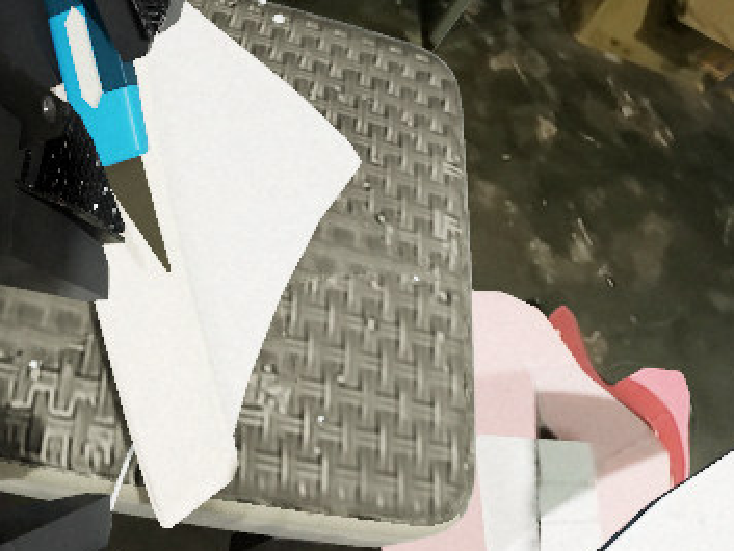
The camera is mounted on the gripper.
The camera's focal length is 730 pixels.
Estimate, in the real 3D scene, the distance from the spot at pixel (260, 102) to the spot at pixel (285, 439). In m, please.
0.181 m
Which of the spot at pixel (260, 102) and the spot at pixel (244, 460) is at the greater distance from the camera?
the spot at pixel (260, 102)
I'd like to know which is nearer the camera: the spot at pixel (651, 391) or the wicker stool at (348, 433).
the wicker stool at (348, 433)
At what distance from the camera does the spot at pixel (57, 150) appear? In m, please.
0.145 m
What's the straight distance from the wicker stool at (348, 433) over to the spot at pixel (244, 460)? In m, please.
0.051 m
